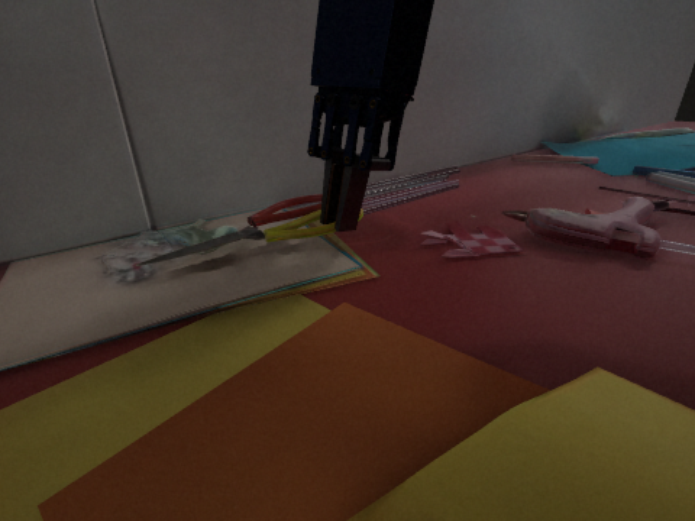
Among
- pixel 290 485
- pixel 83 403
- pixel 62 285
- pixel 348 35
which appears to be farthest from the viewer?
pixel 62 285

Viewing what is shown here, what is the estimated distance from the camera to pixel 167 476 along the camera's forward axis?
166 millimetres

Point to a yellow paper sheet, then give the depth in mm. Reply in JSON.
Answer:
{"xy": [83, 431], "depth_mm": 186}

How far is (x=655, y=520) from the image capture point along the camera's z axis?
152 millimetres

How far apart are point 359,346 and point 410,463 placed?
0.276ft

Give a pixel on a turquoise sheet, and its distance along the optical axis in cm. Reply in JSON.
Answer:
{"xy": [691, 152], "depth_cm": 69.3}

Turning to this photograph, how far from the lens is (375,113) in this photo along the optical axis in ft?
0.927

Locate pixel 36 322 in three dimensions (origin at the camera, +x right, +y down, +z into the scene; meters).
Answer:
(-0.234, 0.046, 0.265)

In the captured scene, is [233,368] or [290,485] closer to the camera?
[290,485]

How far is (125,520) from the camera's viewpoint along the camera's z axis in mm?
149

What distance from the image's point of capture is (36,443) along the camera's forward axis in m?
0.179

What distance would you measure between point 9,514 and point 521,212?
1.458 feet

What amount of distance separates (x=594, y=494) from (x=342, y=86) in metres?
0.281

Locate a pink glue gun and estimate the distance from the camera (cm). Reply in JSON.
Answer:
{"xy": [549, 222], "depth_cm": 38.4}

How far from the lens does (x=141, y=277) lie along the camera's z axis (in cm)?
32.2

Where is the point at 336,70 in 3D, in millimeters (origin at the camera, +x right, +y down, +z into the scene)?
(-10, -148, 299)

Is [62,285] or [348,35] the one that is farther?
[62,285]

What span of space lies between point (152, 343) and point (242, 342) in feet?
0.207

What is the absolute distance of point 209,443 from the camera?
0.182 meters

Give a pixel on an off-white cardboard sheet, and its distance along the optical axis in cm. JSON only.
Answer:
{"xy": [35, 301], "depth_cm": 29.0}

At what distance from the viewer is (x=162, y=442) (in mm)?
182
